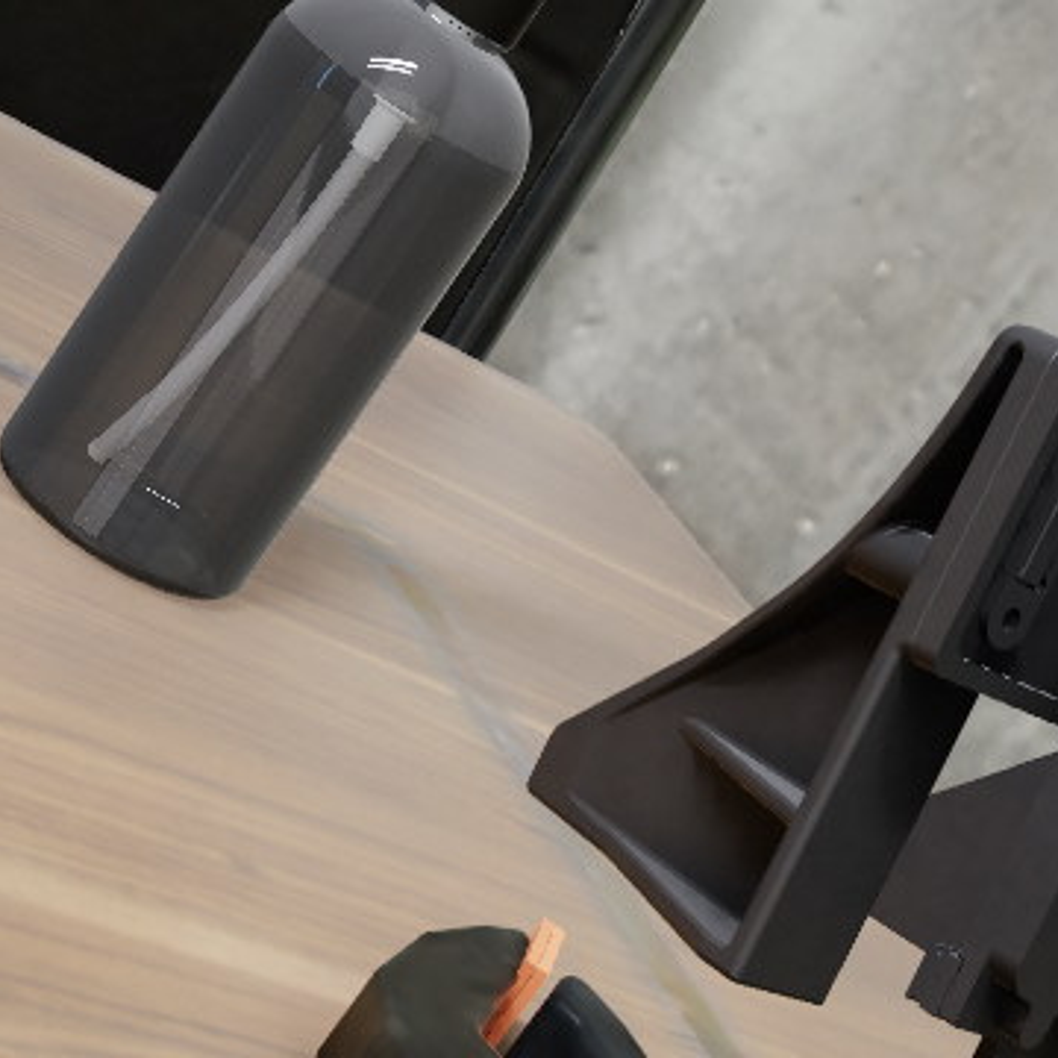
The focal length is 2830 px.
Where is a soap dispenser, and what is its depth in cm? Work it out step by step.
Position in the image: (362, 116)
Opposite edges: (94, 555), (452, 17)
Span in the image = sqrt((452 - 94)^2 + (555 - 17)^2) = 646 px
Real span: about 15.0 cm
Depth = focal length * real span / span in the image = 2830 * 15.0 / 646 = 65.7 cm
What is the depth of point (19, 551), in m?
0.640
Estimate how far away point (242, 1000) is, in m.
0.518
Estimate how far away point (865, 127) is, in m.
1.105
